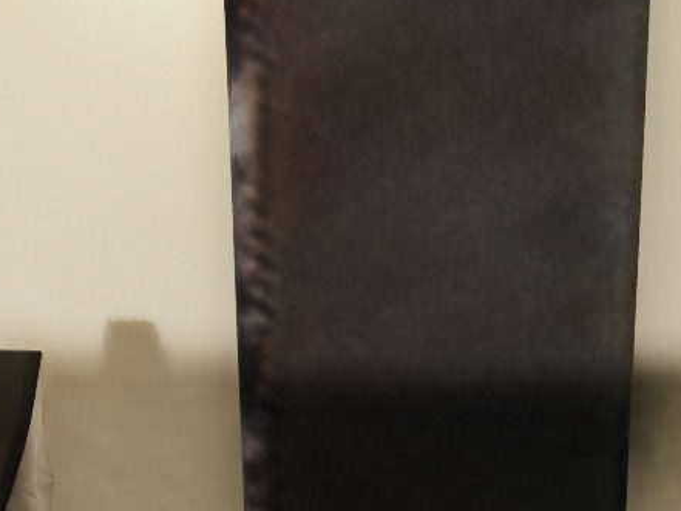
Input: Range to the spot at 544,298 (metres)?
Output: Looks like 0.134 m.
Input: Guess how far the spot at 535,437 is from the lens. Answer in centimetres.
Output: The spot at 535,437 sits about 13.8 cm away.
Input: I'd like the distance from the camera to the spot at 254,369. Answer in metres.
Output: That's 0.136 m.
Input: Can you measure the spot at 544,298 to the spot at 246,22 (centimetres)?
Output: It's about 4.9 cm.
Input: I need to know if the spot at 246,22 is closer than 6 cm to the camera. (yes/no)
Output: no
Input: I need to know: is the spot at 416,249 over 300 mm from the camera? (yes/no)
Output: no
